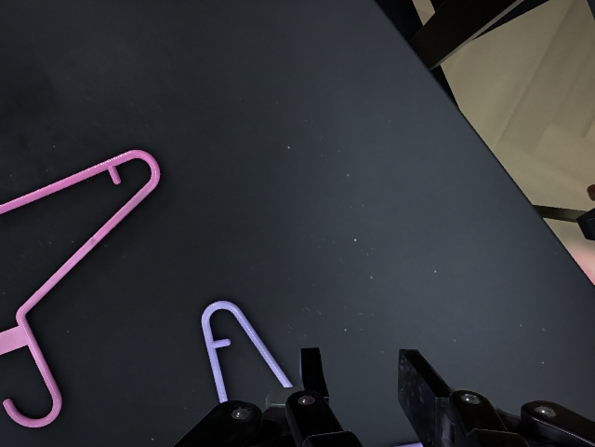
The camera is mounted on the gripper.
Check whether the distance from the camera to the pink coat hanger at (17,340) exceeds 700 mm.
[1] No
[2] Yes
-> 1
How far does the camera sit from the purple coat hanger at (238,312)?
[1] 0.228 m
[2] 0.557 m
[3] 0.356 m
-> 3
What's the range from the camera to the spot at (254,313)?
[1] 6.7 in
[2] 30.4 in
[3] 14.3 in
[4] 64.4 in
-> 3
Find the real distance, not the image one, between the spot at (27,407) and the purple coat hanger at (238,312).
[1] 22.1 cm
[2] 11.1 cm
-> 1
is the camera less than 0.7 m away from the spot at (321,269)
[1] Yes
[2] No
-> 1
